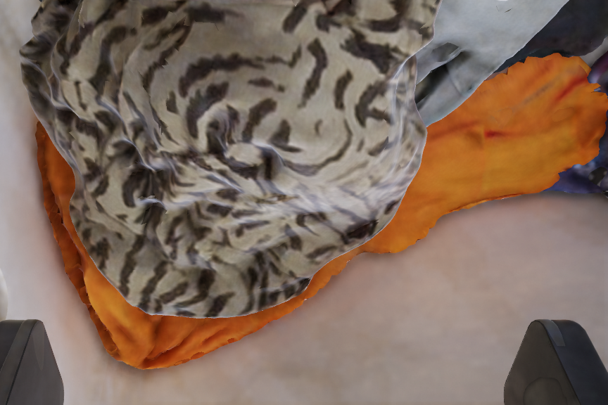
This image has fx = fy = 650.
Left or right of the gripper: point (419, 218)?
=> Right.
In gripper-forward terms, how far away is point (121, 10) from the tips (m)? A rough figure will do.
=> 0.10m.
Which way to the blue patterned cloth located at (575, 174) from the tool tip, left or right?
=> Right.
How far would my fingertips travel in a straight line to get to point (431, 43) (m)? A rough figure will do.
=> 0.16m.
Need the left-right offset of point (121, 10) wrt the fingertips. (in m) A rough figure will do.
=> 0.04m left.
How far must I push the gripper forward so the fingertips line up with the blue patterned cloth located at (575, 174) (m)? A rough figure will do.
=> 0.19m.
